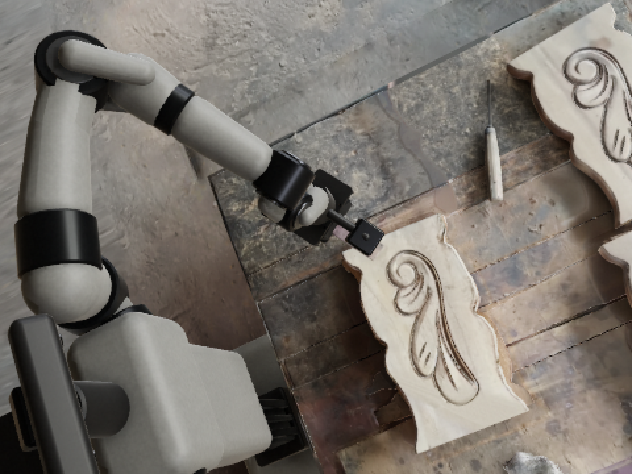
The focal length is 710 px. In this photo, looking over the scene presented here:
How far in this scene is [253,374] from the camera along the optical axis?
6.087 ft

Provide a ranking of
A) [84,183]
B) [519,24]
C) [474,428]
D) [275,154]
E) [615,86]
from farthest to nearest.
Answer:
[519,24]
[615,86]
[474,428]
[275,154]
[84,183]

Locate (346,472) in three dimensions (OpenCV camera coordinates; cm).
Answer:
(5.0, 37.8, 114.4)

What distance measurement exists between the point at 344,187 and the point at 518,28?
0.469 m

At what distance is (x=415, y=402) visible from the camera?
107.6 centimetres

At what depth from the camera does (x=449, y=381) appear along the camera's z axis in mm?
1073

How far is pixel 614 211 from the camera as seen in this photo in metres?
1.121

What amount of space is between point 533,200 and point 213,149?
1.887ft

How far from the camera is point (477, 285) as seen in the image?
1.166 metres

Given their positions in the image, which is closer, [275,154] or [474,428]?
[275,154]

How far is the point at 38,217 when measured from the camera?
746 mm

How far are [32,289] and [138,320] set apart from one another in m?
0.130

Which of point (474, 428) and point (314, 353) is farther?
point (314, 353)

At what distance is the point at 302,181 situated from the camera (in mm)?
880

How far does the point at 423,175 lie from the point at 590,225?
0.925 feet

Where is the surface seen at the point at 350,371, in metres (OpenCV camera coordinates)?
(0.058, 0.225, 1.187)

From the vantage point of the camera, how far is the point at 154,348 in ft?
2.651
